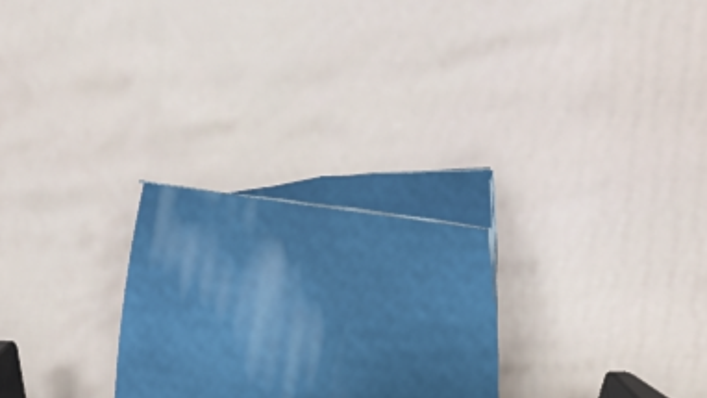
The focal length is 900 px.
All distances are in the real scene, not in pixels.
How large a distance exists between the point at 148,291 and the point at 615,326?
0.226ft

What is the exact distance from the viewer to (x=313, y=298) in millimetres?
124

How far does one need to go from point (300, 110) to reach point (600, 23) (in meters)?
0.044

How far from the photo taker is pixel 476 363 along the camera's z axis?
123 mm

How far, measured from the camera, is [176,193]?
12.9cm

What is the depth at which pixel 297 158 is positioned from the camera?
0.431 feet

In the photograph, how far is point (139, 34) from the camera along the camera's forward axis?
0.129 meters

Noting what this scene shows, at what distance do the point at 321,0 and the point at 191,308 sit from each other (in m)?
0.048

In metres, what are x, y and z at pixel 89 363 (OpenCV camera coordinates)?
(-0.040, 0.025, 0.132)

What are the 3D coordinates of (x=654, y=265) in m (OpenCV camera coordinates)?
(0.044, 0.010, 0.135)

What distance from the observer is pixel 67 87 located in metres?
0.129

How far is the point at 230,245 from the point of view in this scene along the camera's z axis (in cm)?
12.6

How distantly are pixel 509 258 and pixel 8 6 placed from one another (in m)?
0.082

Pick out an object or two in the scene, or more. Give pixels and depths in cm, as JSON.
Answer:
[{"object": "blue folded sheet", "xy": [330, 395], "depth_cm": 12.3}]

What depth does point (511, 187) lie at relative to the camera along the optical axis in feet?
0.437
